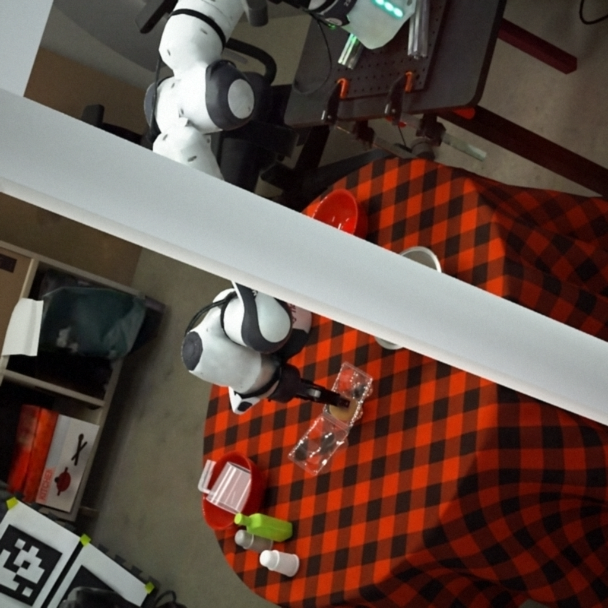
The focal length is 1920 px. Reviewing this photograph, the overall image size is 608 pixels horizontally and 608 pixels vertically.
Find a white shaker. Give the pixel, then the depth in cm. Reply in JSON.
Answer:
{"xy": [268, 560], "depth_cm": 363.6}

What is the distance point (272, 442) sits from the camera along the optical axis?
12.679 feet

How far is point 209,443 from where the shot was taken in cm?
404.6

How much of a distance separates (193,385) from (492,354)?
3776 millimetres

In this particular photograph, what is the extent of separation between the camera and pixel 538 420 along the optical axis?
339.3cm

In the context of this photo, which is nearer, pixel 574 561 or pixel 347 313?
pixel 347 313

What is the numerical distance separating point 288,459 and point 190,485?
5.426ft

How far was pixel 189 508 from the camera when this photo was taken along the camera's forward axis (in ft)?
17.679

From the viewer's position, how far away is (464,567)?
3.464 m

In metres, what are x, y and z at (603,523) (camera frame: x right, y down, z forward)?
(0.567, 0.416, 3.632)

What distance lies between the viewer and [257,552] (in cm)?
375.6

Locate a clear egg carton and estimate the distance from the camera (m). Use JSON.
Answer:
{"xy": [318, 455], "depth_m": 3.701}

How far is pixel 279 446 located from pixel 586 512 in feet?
2.095

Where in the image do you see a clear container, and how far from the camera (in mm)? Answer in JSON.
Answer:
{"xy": [234, 495], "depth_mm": 3816}

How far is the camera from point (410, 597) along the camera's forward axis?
11.529 ft

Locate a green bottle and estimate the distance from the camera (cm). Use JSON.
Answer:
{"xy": [254, 525], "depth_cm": 367.3}

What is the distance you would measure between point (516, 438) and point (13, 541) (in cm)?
234.8

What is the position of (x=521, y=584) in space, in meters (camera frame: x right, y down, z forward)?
(0.396, 0.511, 3.495)

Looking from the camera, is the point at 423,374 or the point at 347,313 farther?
the point at 423,374

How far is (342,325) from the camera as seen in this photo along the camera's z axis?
3799 millimetres

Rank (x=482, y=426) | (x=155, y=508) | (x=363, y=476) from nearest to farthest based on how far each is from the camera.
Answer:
(x=482, y=426) < (x=363, y=476) < (x=155, y=508)
